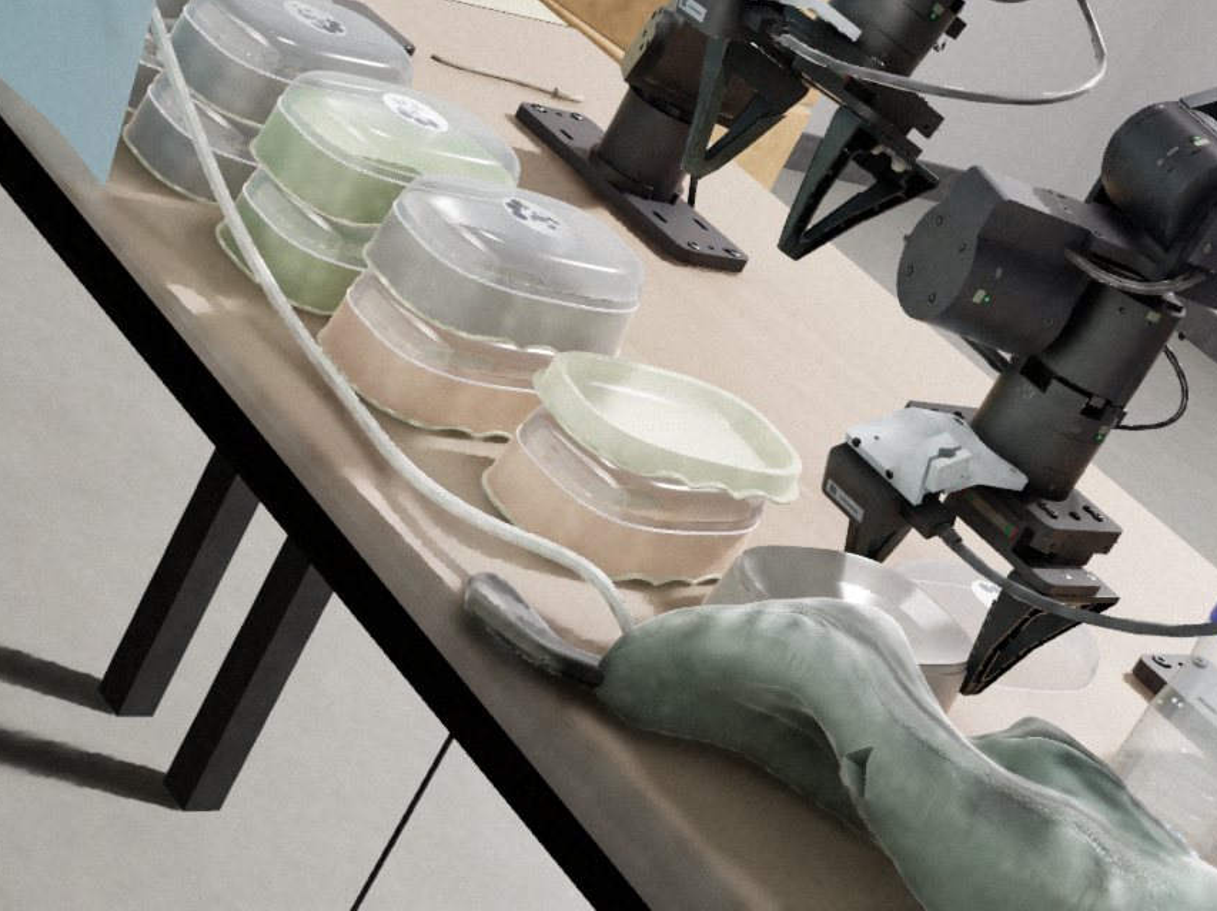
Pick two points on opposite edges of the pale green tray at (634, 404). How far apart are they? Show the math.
True size: about 14.1 cm
Edges: (533, 387), (801, 465)
Apparent size = sqrt((801 - 533)^2 + (465 - 387)^2) = 279 px
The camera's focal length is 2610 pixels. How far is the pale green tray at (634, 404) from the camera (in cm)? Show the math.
Depth = focal length * true size / apparent size = 2610 * 14.1 / 279 = 131.9 cm
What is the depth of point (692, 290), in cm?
166.5
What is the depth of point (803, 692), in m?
1.054
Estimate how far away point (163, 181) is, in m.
1.402
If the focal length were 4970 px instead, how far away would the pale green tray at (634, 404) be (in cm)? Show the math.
Depth = focal length * true size / apparent size = 4970 * 14.1 / 279 = 251.2 cm
